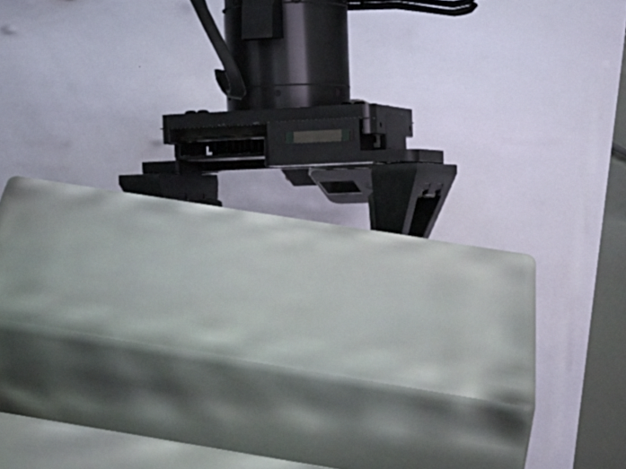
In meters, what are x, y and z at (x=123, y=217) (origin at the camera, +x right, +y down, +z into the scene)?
(-0.075, -0.007, 0.680)

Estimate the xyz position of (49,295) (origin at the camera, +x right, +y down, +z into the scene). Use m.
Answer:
(-0.099, 0.023, 0.648)

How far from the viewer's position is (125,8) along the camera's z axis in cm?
103.1

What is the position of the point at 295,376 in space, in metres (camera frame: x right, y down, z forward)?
(-0.007, 0.052, 0.626)

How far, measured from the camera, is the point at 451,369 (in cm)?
62.6

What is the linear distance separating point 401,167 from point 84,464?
215 mm

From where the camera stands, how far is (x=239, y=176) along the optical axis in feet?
3.04

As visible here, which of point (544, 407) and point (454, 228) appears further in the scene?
point (454, 228)

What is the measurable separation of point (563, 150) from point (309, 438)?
0.35 meters

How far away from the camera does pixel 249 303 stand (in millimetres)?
648

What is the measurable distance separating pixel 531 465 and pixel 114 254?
237 millimetres

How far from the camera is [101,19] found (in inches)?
40.27

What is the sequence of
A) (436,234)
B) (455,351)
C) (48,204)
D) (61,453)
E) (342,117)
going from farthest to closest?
(436,234) → (342,117) → (48,204) → (455,351) → (61,453)

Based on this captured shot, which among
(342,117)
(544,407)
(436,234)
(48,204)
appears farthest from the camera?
(436,234)

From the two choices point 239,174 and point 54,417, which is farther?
point 239,174

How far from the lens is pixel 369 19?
102.9 cm

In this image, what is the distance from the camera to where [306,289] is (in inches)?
25.74

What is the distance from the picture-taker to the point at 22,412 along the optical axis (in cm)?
67.2

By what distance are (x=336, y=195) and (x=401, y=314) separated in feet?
0.73

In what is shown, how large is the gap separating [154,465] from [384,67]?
0.46 metres

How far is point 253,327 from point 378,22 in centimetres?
42.5

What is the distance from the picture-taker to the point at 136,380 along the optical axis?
645mm

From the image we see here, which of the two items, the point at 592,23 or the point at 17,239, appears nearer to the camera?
the point at 17,239
